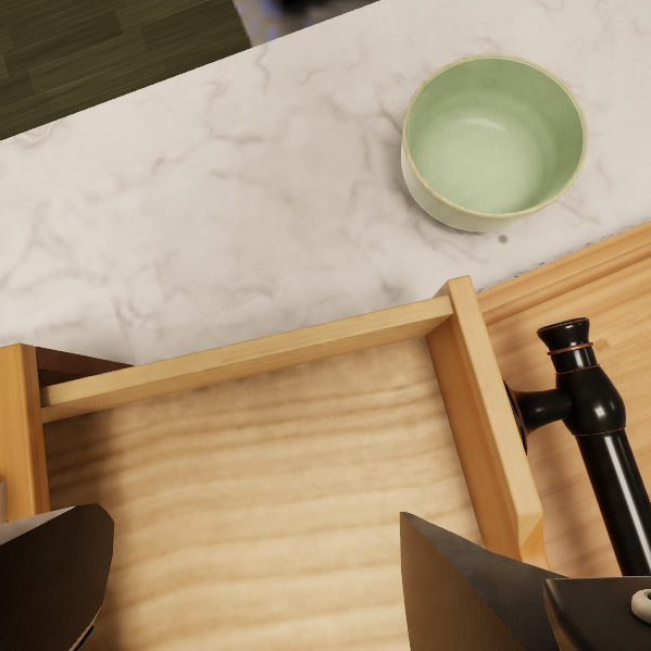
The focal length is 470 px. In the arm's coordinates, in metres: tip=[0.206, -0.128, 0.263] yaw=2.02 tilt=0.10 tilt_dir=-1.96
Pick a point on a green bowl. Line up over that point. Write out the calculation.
Green bowl: pixel (496, 132)
Spot straight below the gripper: (310, 454)
Offset right in the image ≈ 0.138 m
Offset up in the image ≈ 0.230 m
Image right, in the arm's axes = (cos(yaw), sin(yaw)) = (cos(2.02), sin(2.02)) = (-0.434, 0.901)
Image up, in the arm's axes = (-sin(yaw), cos(yaw)) = (-0.901, -0.434)
Move = offset right × image right + offset up × image up = 0.138 × (-0.434, 0.901) + 0.230 × (-0.901, -0.434) = (-0.267, 0.025) m
Target = tip + move = (0.206, -0.128) + (-0.267, 0.025) = (-0.061, -0.103) m
Length of the move = √((-0.267)² + 0.025²) = 0.268 m
Lined up to begin with (within 0.02 m)? 0.268 ≥ 0.02, so no
